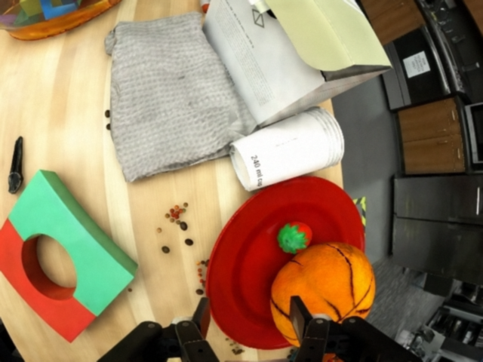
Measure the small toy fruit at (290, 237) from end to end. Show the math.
Real span ≈ 4.2 cm
Edge pixels: (278, 242), (311, 231)
Apparent span = sqrt((311 - 278)^2 + (242 - 231)^2) = 35 px
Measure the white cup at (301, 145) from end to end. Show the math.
Real span ≈ 13.2 cm
Edge pixels: (236, 174), (340, 128)
Apparent span = sqrt((340 - 236)^2 + (174 - 128)^2) = 114 px
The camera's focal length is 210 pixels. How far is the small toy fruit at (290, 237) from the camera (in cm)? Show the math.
Depth = focal length * real span / apparent span = 210 * 4.2 / 35 = 25.2 cm
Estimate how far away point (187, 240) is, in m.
0.23
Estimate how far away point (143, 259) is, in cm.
21.7
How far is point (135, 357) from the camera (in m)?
0.07
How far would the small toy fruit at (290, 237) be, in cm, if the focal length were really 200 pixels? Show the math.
Depth = focal length * real span / apparent span = 200 * 4.2 / 35 = 24.0 cm
